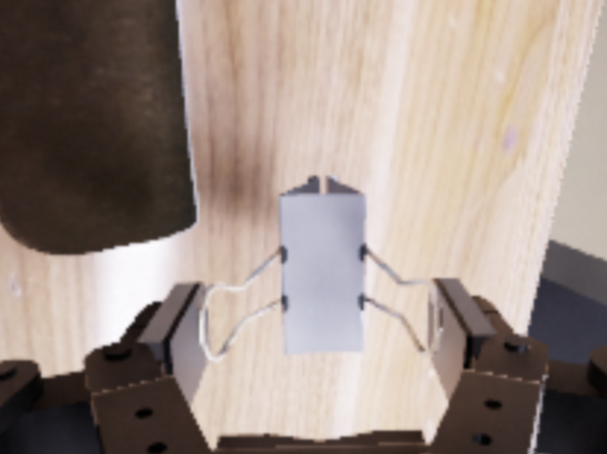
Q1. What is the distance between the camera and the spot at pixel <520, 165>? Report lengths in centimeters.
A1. 28.9 cm, roughly.

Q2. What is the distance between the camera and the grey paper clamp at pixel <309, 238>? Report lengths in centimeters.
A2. 17.3 cm, roughly.

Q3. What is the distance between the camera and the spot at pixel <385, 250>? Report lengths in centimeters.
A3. 27.0 cm, roughly.

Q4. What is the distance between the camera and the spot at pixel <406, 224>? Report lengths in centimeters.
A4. 27.1 cm, roughly.

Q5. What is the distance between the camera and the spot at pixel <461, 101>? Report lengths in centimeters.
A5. 26.5 cm, roughly.

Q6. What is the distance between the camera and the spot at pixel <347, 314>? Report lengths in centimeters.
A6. 17.9 cm, roughly.

